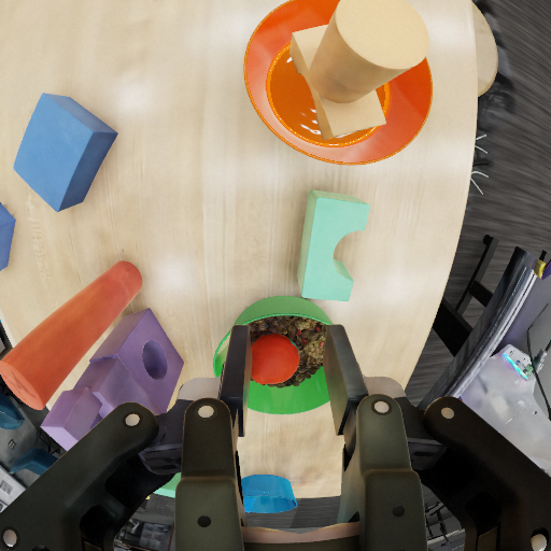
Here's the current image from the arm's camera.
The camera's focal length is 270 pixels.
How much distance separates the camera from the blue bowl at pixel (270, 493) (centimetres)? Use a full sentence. The camera sees the blue bowl at pixel (270, 493) at a depth of 35.3 cm.
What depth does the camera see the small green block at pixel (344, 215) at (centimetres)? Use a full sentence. From the lens, the small green block at pixel (344, 215) is about 17.6 cm away.
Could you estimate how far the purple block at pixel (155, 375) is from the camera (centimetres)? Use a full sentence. The estimated depth of the purple block at pixel (155, 375) from the camera is 24.3 cm.
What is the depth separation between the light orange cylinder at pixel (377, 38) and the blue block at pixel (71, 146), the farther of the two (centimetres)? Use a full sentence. In this image, the blue block at pixel (71, 146) is behind the light orange cylinder at pixel (377, 38) by roughly 8.2 cm.
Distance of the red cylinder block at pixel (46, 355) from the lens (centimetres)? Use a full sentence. Seen from the camera, the red cylinder block at pixel (46, 355) lies at a depth of 11.2 cm.
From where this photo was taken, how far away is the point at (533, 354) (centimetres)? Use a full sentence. The depth of the point at (533, 354) is 44.4 cm.
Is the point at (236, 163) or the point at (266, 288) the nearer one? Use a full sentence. Looking at the point at (236, 163) and the point at (266, 288), the camera sits closer to the point at (236, 163).
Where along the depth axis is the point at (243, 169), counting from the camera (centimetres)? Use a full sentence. The range from the camera to the point at (243, 169) is 19.9 cm.
